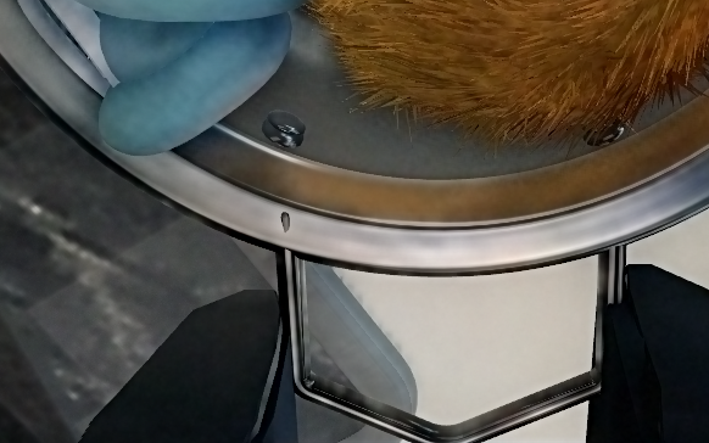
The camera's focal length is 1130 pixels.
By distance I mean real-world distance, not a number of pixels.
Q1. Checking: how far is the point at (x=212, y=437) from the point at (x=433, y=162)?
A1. 1.5 inches.

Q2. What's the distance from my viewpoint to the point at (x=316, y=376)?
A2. 5.1 inches.

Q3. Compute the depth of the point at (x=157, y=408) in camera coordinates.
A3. 4.2 inches.

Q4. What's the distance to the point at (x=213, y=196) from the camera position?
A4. 4.6 inches.

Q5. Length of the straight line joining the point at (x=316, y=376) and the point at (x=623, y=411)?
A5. 1.5 inches.

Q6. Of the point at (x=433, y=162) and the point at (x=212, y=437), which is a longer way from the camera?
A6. The point at (x=433, y=162).

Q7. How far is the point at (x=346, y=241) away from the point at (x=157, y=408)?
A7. 1.0 inches.

